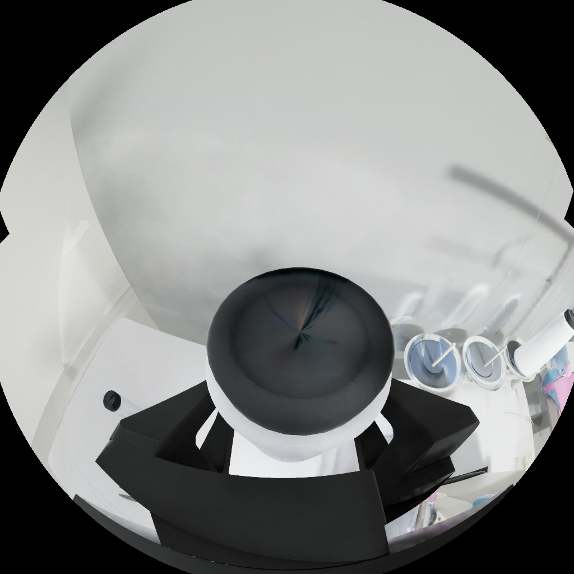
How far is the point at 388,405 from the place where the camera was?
2.16 inches

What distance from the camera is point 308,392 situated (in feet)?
0.119

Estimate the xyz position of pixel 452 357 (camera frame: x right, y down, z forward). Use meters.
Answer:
(0.310, 0.132, 0.289)

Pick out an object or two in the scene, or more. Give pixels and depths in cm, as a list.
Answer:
- thread spool holder [431,372]: 27.4 cm
- large white thread cone [291,336]: 4.5 cm

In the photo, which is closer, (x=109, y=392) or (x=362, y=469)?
(x=362, y=469)

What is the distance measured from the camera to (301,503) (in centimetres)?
2.5

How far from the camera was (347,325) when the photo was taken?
0.152 feet

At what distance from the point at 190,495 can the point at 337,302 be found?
0.059 meters

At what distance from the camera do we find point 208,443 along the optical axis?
0.075m

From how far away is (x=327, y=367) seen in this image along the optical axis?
4.0 centimetres

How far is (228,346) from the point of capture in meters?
0.042

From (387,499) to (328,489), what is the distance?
44 millimetres

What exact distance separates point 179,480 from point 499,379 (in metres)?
0.509

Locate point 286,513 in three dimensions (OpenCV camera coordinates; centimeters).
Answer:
(0.0, 4.4, 2.3)

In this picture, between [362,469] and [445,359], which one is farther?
[445,359]

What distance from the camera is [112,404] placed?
20.8cm

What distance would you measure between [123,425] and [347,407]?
60 millimetres

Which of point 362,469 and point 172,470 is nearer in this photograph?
point 172,470
